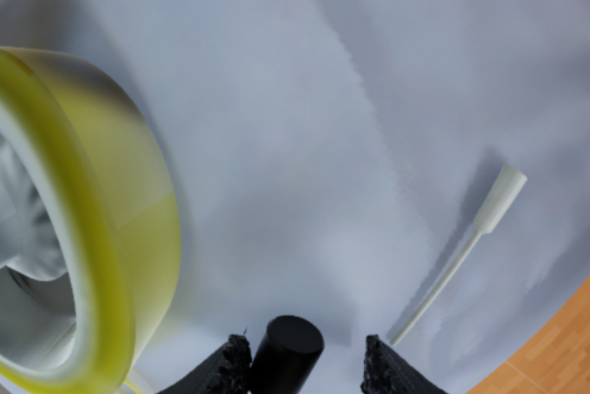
Q: Relative to the gripper, how far over to the left or right is pixel [104, 72]? A rough figure will do.
A: 6 cm to the left.
Q: Relative to the gripper, how far over to the left or right is pixel [175, 213]? A rough figure will do.
A: 4 cm to the left.
Q: How far vertically does pixel [175, 213] sit from the gripper's forward line, in the gripper's own frame? A rough figure will do.
A: 4 cm up.
